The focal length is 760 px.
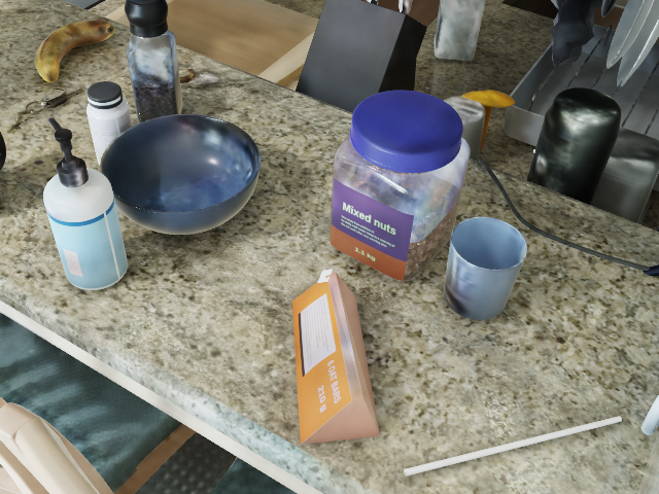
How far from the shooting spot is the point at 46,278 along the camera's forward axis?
824 mm

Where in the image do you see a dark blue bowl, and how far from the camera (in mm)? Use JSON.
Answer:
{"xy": [163, 153], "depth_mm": 947}

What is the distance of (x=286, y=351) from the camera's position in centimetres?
76.8

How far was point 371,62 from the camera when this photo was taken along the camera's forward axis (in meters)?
1.095

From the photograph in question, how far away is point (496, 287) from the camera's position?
764mm

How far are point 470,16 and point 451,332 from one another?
29.27 inches

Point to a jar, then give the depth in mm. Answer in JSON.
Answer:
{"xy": [402, 234], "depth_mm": 786}

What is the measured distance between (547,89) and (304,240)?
0.664 metres

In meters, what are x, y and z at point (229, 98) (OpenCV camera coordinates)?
(-0.144, -0.213, 1.082)

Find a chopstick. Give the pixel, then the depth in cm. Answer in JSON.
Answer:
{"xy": [421, 469], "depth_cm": 67.5}

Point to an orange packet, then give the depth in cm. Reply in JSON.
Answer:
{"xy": [337, 346], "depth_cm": 72.1}

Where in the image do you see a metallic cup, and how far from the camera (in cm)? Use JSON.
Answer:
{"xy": [481, 296], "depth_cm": 77.5}

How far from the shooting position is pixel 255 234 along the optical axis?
34.92 inches

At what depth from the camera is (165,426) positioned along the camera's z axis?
1110 millimetres

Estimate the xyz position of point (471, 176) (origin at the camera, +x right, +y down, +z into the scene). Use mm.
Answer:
(184, -91, 980)

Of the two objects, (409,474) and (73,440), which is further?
(73,440)

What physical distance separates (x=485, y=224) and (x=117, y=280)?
1.313ft

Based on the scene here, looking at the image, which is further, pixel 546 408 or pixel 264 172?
pixel 264 172

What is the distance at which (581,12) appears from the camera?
1239mm

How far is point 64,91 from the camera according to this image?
107.1 centimetres

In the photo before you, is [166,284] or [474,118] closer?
[166,284]

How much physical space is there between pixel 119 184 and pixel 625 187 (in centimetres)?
65.8
